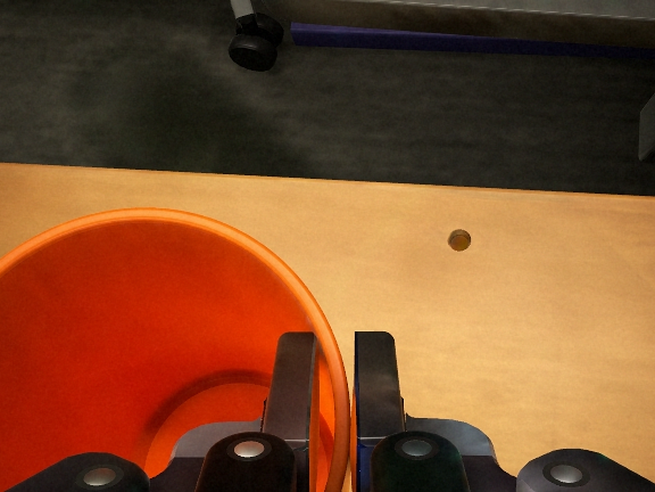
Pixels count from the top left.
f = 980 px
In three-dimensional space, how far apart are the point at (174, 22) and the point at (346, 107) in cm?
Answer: 28 cm.
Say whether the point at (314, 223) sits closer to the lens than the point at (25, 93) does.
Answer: Yes.
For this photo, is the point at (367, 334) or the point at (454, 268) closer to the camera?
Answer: The point at (367, 334).
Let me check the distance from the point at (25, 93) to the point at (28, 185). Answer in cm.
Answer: 98 cm.
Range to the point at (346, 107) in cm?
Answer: 126 cm.
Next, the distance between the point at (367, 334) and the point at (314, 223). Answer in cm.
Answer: 23 cm.
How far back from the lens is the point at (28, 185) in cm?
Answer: 43 cm.
